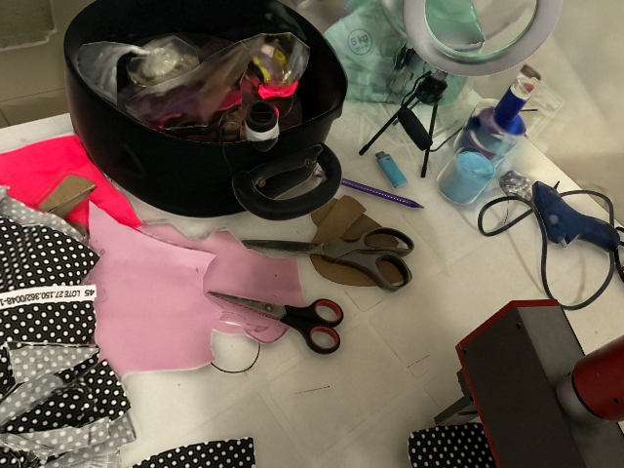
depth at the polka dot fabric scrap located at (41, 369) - 42.5 centimeters
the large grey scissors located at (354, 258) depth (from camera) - 61.3 centimeters
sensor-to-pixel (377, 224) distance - 67.1 centimeters
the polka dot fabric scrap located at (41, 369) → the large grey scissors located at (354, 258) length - 33.3 centimeters
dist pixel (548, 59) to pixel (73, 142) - 71.3 centimeters
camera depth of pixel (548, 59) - 86.3 centimeters
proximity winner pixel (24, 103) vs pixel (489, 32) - pixel (489, 32)
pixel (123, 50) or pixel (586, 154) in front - pixel (123, 50)
